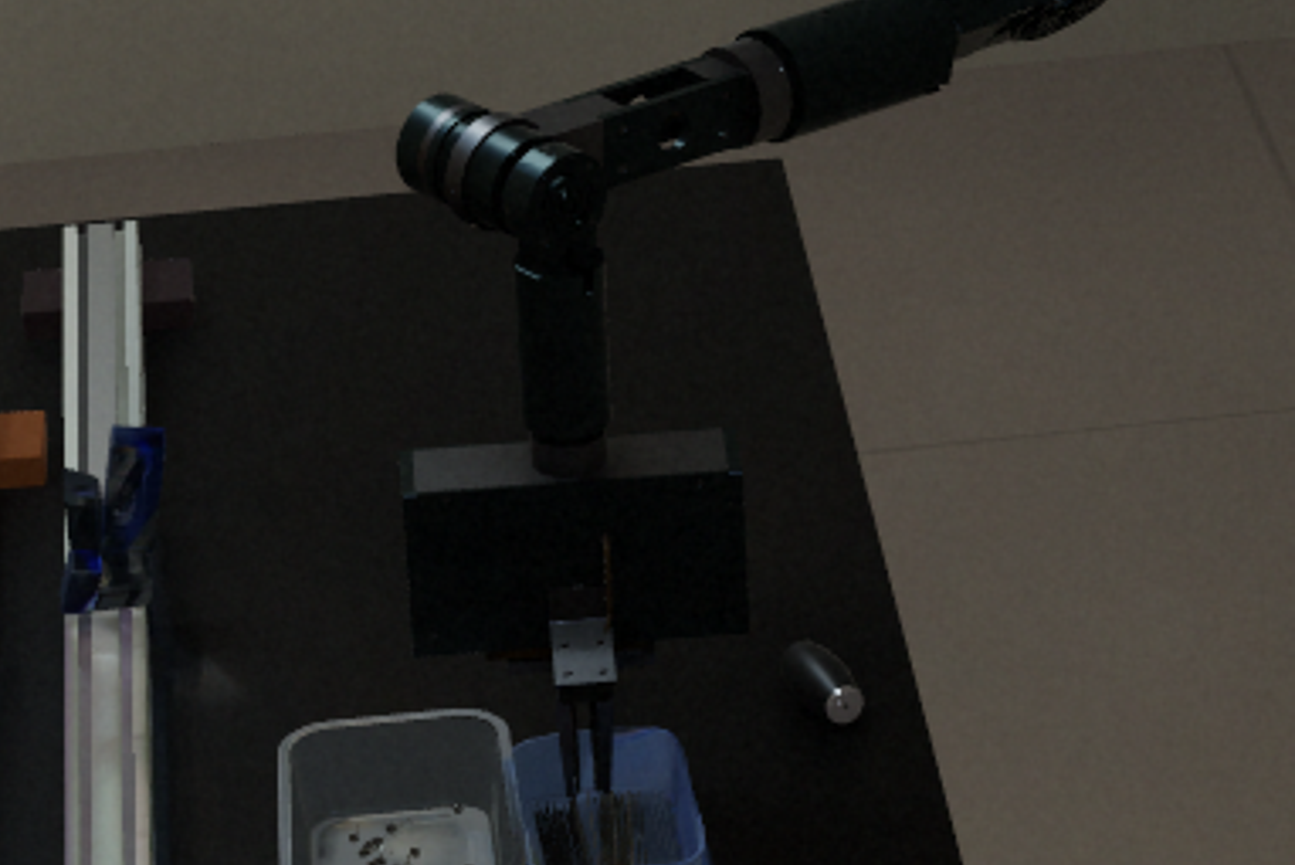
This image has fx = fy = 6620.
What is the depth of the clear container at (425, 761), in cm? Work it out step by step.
Physical span ≈ 10.8 cm
Opposite edges: (278, 849), (521, 828)
Span in pixels = sqrt((521 - 278)^2 + (849 - 828)^2) = 244 px
Depth = focal length * physical span / span in pixels = 6620 * 10.8 / 244 = 293.0 cm
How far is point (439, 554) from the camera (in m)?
2.936
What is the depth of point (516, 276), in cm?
288.4
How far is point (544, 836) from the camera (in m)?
3.011
